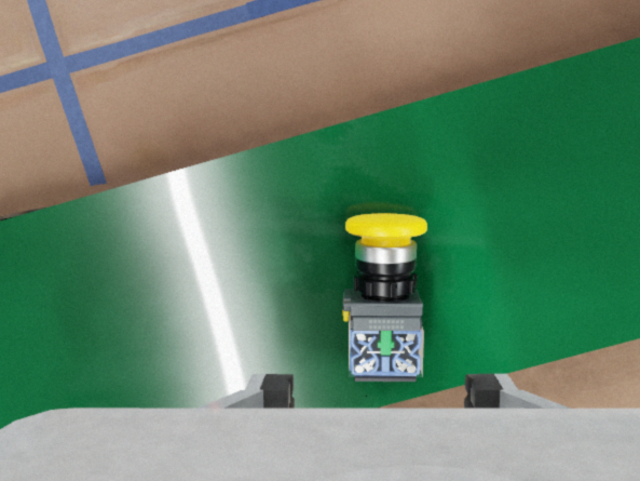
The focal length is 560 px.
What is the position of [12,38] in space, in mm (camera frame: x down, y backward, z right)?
(-123, -355, -188)

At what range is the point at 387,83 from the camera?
13.54 inches

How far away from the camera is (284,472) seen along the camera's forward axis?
0.120m

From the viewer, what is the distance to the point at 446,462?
4.79 inches

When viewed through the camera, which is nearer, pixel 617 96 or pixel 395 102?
pixel 617 96

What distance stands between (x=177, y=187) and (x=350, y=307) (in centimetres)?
10.8

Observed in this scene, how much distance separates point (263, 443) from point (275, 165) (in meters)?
0.175

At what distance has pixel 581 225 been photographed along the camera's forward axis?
0.281 meters

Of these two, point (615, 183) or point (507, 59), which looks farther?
point (507, 59)

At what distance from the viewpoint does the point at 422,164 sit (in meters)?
0.281

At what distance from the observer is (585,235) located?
0.924ft

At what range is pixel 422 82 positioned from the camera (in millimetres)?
342

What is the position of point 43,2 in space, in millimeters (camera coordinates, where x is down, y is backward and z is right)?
(-144, -350, -166)

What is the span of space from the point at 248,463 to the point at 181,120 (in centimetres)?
27.2

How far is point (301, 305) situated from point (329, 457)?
0.173 m

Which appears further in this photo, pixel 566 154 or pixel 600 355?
pixel 600 355

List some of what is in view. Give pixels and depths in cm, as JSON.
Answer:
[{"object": "yellow-capped button", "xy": [389, 298], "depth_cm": 26.1}]

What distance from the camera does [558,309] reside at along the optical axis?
28.7 centimetres
